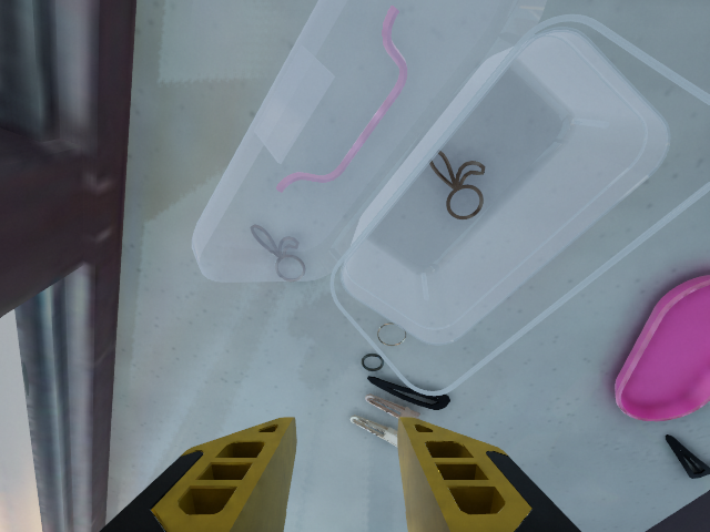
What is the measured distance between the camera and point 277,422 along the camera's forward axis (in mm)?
121

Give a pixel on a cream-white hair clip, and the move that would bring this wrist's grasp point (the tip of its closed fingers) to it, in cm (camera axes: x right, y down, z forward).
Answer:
(386, 430), offset (2.9, 7.5, 16.4)

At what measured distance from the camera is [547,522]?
0.071 m

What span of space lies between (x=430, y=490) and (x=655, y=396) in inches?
10.78

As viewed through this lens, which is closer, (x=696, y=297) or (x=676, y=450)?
(x=696, y=297)

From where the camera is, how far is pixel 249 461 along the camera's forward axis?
95 millimetres

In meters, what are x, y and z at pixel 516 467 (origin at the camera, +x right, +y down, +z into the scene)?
(0.041, 0.052, 0.092)

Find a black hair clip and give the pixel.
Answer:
(673, 444)

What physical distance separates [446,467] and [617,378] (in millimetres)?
232

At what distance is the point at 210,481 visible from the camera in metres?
0.086

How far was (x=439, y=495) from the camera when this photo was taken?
8.0cm

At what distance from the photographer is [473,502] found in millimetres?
85

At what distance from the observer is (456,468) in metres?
0.095

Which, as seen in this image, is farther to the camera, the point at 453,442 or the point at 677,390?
the point at 677,390

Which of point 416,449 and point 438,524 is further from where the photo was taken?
point 416,449

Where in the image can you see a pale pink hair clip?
(404, 410)

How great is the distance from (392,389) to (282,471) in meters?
0.175

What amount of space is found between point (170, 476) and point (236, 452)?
0.023 m

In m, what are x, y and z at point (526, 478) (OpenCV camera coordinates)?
(0.042, 0.051, 0.087)

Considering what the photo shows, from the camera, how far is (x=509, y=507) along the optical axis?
7.6 centimetres

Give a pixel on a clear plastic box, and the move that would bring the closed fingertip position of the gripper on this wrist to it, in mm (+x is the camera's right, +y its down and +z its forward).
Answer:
(372,93), offset (8, -112, -20)
